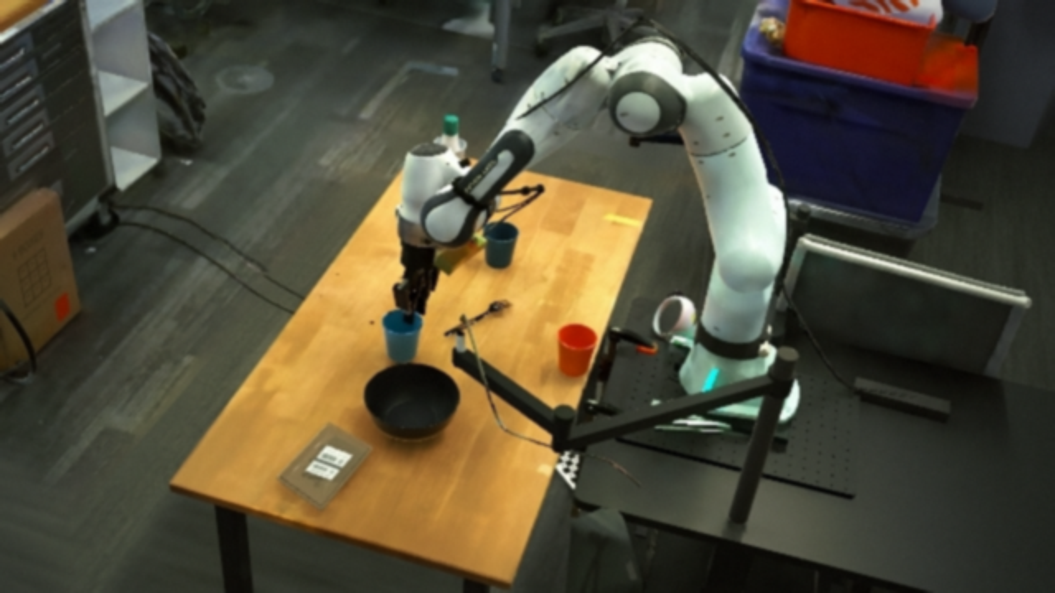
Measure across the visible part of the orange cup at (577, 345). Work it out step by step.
Physical size ~ 10.6 cm
Edge pixels: (577, 322), (577, 377)
Apparent size = 377 - 322 = 55 px
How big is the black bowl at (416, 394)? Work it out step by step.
Physical size ~ 17.1 cm
Edge pixels: (364, 401), (459, 401)
Apparent size = 459 - 364 = 95 px
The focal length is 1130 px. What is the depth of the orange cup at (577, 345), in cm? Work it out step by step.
Distance from the camera = focal length * physical size / apparent size = 1130 * 10.6 / 55 = 217.8 cm
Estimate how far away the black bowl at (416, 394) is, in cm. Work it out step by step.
Distance from the camera = focal length * physical size / apparent size = 1130 * 17.1 / 95 = 203.4 cm
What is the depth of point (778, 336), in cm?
231.6
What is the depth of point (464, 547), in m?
1.847
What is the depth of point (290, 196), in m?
3.920
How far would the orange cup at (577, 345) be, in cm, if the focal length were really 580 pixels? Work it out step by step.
Distance from the camera = focal length * physical size / apparent size = 580 * 10.6 / 55 = 111.8 cm
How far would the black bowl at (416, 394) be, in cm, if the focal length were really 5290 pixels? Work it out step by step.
Distance from the camera = focal length * physical size / apparent size = 5290 * 17.1 / 95 = 952.2 cm
